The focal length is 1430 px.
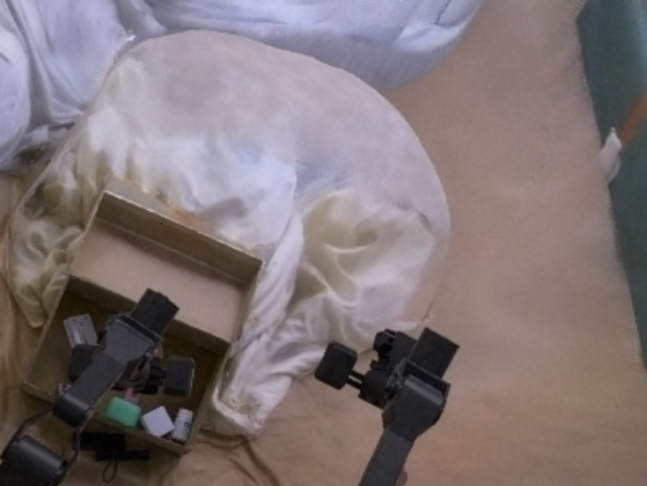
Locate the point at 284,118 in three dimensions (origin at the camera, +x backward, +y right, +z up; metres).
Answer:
(-2.557, -0.070, 0.223)

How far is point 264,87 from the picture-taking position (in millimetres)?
2600

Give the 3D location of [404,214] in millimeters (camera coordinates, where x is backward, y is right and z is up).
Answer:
(-2625, 150, 52)

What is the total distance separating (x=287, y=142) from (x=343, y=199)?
145mm

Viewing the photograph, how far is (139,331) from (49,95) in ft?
2.082

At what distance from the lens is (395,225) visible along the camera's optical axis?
260.6 centimetres

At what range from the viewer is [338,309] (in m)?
2.502

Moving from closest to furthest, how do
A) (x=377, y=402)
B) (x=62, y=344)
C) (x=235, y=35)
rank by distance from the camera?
(x=377, y=402) → (x=62, y=344) → (x=235, y=35)

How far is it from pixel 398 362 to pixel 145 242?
0.556 metres

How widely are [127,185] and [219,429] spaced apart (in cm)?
44.6

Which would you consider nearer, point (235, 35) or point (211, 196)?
point (211, 196)

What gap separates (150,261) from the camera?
2359 mm

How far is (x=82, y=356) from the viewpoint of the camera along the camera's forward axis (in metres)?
2.169

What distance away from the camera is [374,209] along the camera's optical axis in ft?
8.510

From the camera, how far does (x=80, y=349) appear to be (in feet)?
7.127

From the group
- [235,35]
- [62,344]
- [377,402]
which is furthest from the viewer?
[235,35]

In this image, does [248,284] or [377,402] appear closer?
[377,402]

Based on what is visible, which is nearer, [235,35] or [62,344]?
[62,344]

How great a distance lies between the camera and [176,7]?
8.875 ft

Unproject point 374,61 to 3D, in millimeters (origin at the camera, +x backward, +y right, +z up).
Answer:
(-2945, 104, 375)

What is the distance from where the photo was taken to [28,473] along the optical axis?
1800mm

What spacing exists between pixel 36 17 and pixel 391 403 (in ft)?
3.413

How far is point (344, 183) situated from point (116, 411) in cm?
60.0
